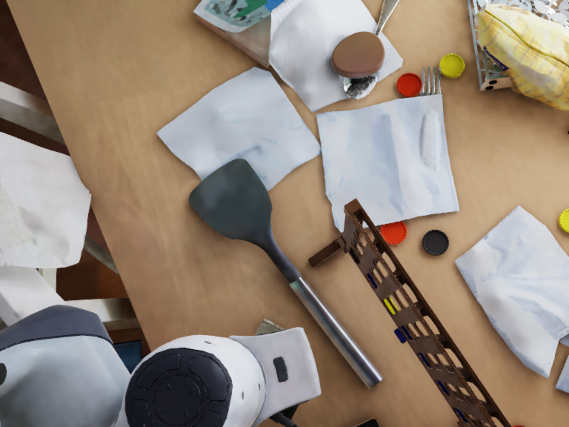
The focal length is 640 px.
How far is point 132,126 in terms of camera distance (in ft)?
2.828

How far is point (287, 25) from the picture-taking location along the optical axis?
0.814 m

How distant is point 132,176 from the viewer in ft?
2.779

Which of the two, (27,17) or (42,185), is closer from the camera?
(42,185)

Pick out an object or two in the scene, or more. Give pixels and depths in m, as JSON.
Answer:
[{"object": "yellow disc", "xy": [450, 61], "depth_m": 0.849}, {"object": "white paper", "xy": [247, 126], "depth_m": 0.840}, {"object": "yellow pouch", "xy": [547, 47], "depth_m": 0.761}, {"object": "brown game rack", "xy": [420, 343], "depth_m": 0.646}, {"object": "crumpled paper", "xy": [533, 281], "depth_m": 0.777}]

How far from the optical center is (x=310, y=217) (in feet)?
2.695

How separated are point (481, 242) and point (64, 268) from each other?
3.703ft

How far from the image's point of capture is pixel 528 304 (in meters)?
0.762

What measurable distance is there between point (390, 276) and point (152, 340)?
36.8cm

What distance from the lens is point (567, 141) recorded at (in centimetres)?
82.2

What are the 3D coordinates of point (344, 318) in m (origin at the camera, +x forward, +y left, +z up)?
(0.792, -0.074, -0.130)

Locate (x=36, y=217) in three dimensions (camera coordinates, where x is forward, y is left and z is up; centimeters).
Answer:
(72.2, 28.0, -0.5)

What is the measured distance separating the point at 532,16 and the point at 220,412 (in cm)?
60.9

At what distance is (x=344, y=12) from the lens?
847 millimetres

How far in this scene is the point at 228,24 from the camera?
849 mm

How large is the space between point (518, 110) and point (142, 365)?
61.8 cm

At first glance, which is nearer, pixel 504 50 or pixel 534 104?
pixel 504 50
